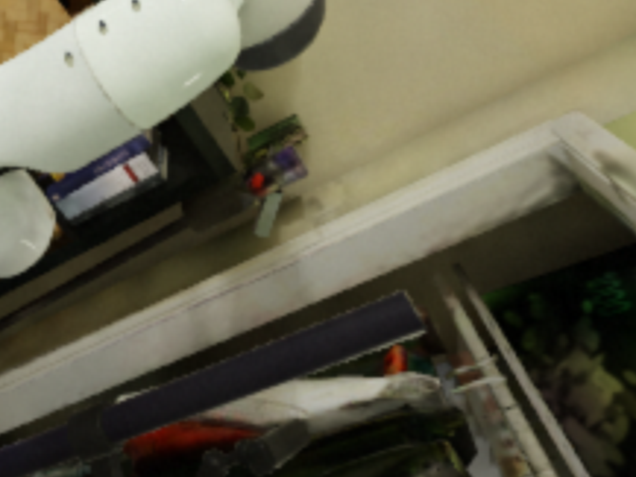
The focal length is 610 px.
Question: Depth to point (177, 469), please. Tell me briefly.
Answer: 1.42 m, roughly.

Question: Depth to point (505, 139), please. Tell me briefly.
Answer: 1.58 m, roughly.

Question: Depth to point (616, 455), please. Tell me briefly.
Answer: 1.48 m, roughly.

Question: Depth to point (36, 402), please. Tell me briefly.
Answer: 1.69 m, roughly.

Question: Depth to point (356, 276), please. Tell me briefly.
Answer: 1.60 m, roughly.

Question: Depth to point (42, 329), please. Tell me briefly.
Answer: 1.83 m, roughly.

